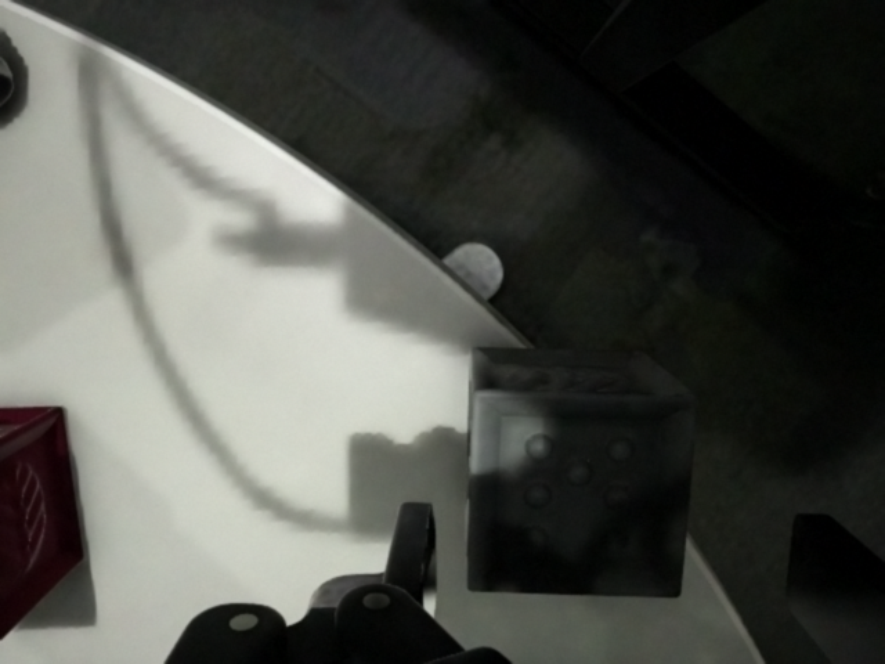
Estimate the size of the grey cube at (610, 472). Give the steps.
Physical span ≈ 5.5 cm
Endpoints: (466, 468), (691, 475)
Span in pixels = √((691 - 466)² + (475 - 468)²) = 225 px
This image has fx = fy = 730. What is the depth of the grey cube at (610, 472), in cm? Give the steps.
Distance = focal length × physical span / span in pixels = 730 × 5.5 / 225 = 17.8 cm
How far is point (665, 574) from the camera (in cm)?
18.5
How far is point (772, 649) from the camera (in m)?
1.050
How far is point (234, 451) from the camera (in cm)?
23.8
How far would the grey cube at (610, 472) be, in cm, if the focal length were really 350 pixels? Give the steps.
Distance = focal length × physical span / span in pixels = 350 × 5.5 / 225 = 8.6 cm
